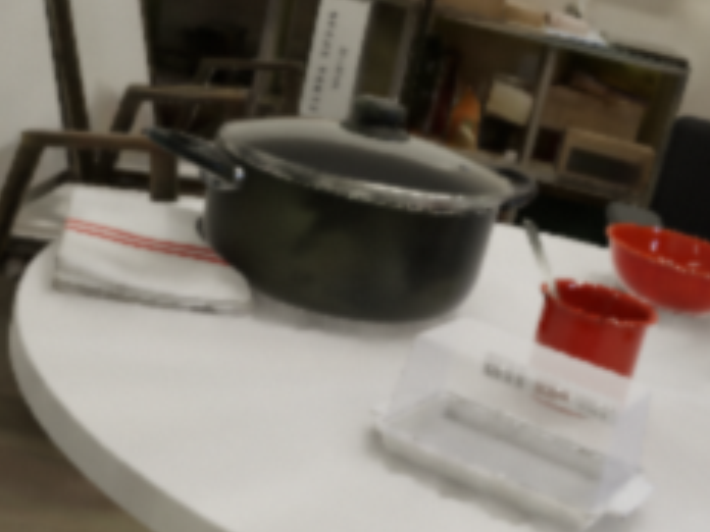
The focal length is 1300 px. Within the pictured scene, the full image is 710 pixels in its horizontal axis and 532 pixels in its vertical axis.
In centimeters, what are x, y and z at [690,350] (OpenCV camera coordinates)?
(30.8, 7.7, 117.5)

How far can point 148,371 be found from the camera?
86.7 centimetres

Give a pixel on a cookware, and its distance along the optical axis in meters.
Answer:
(377, 154), 1.033 meters

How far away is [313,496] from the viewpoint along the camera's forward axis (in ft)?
2.439

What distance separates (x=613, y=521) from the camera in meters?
0.793

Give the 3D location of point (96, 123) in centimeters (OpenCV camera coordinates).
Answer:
(-53.2, -29.4, 277.9)

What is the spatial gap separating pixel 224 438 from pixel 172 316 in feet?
0.657

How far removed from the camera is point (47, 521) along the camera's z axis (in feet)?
6.916

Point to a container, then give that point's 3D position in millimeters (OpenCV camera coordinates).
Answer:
(530, 441), at (105, 105, 771)

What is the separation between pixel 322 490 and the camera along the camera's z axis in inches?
29.65

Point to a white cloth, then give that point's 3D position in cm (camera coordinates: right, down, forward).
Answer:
(148, 270), at (-15.3, 0.4, 99.8)

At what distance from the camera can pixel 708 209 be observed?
2544mm

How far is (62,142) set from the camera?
2059 millimetres

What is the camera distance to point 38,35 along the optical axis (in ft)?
8.135

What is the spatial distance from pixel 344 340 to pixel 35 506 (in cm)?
129.3

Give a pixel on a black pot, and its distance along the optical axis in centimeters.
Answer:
[261,212], 101.8 centimeters
